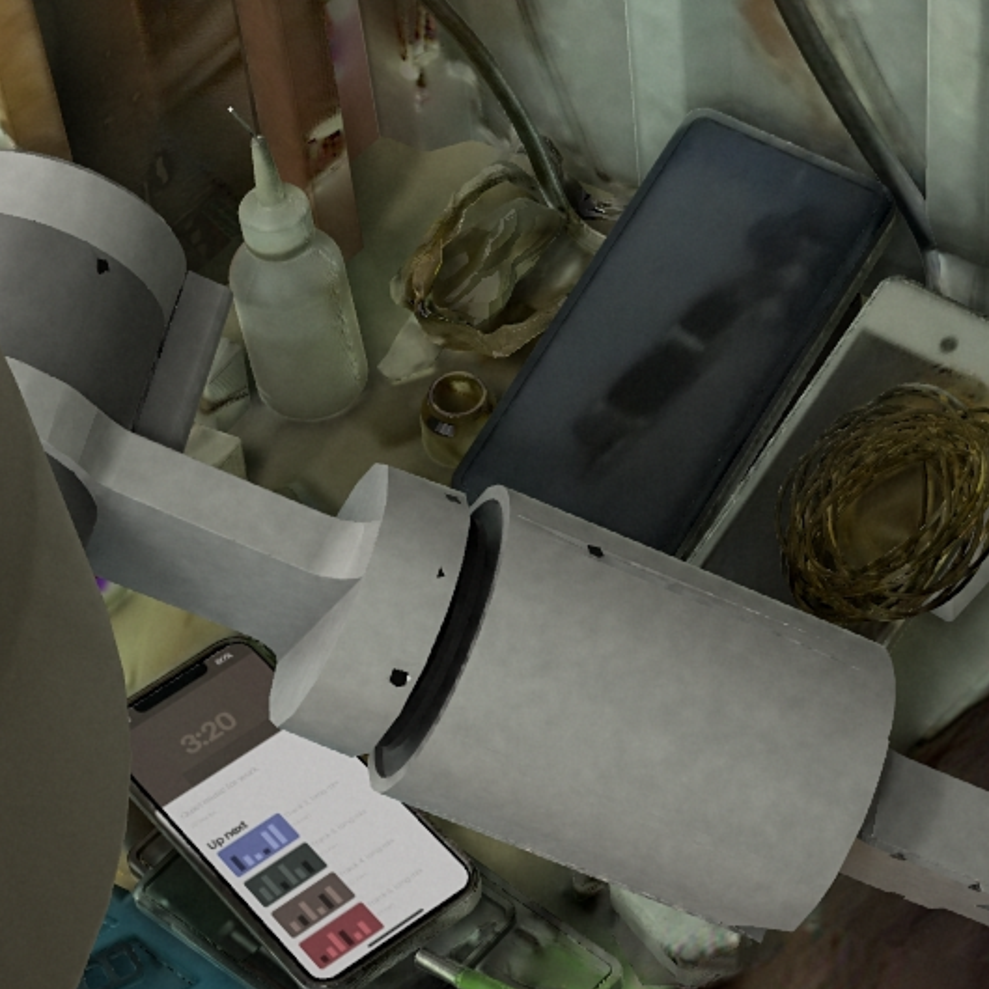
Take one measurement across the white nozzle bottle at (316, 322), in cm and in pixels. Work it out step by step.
Actual span ≈ 3.8 cm
Opposite edges: (244, 339), (356, 313)
Span in pixels = √((356 - 244)² + (339 - 313)²) = 115 px
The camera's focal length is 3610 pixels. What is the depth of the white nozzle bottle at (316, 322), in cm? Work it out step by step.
Depth = focal length · actual span / span in pixels = 3610 · 3.8 / 115 = 119.3 cm
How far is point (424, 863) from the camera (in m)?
1.06
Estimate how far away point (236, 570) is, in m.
0.76
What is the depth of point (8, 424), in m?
0.21
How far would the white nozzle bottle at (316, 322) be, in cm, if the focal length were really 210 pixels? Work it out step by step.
Depth = focal length · actual span / span in pixels = 210 · 3.8 / 115 = 6.9 cm
